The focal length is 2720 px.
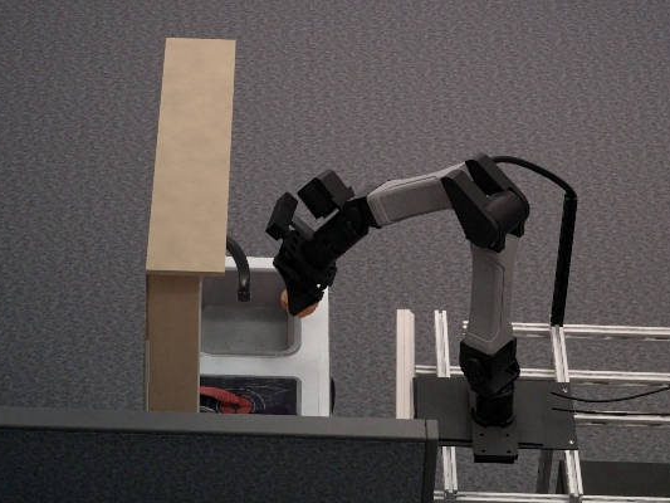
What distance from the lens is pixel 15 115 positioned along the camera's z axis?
6.169 meters

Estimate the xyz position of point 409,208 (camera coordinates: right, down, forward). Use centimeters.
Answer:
(11.4, -6.7, 417.5)

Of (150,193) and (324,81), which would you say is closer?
(150,193)

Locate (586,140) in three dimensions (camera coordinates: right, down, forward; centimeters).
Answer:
(57.2, -25.3, 618.8)

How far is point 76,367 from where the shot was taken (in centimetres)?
542.6

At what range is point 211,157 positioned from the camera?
412.8cm

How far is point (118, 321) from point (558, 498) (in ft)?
5.171

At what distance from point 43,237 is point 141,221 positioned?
8.49 inches

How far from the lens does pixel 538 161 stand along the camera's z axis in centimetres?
610.8

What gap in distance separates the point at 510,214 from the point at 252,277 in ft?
2.266

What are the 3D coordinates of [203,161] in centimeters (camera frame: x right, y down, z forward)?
(-20.0, -13.6, 411.9)

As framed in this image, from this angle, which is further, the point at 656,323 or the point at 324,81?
the point at 324,81

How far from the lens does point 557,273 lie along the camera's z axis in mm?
4471

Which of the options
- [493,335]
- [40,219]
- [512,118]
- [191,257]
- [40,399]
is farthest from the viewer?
[512,118]

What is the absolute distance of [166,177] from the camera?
13.382ft

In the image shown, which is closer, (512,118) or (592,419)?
(592,419)

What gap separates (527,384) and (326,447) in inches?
23.20

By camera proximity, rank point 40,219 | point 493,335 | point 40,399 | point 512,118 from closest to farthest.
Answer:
point 493,335, point 40,399, point 40,219, point 512,118

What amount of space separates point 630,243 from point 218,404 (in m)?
1.763

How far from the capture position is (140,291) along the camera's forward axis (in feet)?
18.519

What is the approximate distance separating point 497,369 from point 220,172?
1.751ft

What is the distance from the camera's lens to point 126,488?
12.935 ft

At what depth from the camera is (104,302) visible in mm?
5608
